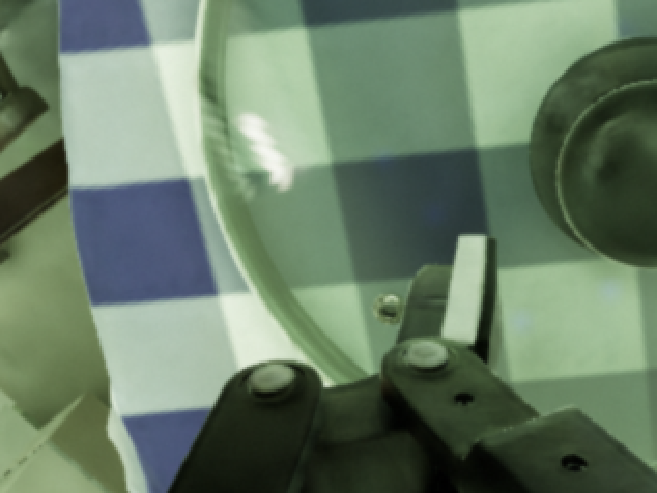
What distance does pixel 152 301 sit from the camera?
299 mm

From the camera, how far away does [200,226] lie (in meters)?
0.285

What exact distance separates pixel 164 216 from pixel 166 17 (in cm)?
6.1

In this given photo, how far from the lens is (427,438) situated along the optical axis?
10.2 centimetres

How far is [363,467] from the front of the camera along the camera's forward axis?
0.110 meters

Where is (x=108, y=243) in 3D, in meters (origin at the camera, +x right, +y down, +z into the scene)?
(-0.065, -0.002, 0.293)

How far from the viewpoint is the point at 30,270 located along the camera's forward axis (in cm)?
121.9

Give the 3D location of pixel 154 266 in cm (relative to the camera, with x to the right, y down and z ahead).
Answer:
(-5.2, 0.5, 29.4)

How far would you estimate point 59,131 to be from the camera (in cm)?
112.9

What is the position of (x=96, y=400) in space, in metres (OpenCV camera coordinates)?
(-0.288, 0.194, 1.262)

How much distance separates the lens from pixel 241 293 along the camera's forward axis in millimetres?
292

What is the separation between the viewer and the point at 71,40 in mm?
266

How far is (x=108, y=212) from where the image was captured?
288mm
